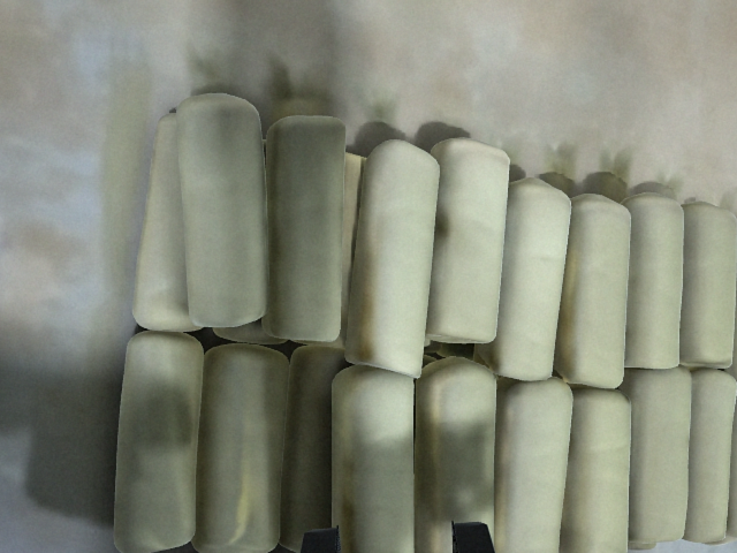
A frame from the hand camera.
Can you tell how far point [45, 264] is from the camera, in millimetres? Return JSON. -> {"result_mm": 207}
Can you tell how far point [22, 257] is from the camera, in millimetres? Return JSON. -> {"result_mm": 205}
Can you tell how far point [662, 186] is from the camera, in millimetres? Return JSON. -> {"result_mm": 301}
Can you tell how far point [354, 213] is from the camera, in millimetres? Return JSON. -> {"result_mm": 220}
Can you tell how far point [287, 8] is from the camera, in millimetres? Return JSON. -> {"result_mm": 241}
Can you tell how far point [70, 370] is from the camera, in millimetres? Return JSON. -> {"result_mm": 208}
